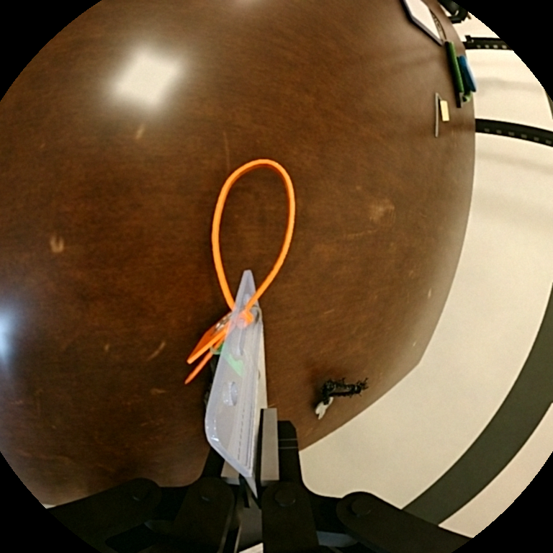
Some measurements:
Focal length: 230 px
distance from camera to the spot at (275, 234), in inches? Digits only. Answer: 3.8
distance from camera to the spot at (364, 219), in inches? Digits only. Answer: 5.0
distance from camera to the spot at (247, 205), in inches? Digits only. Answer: 3.4
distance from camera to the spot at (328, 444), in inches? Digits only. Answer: 40.4
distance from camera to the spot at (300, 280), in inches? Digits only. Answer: 4.5
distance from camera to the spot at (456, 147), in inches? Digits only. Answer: 7.6
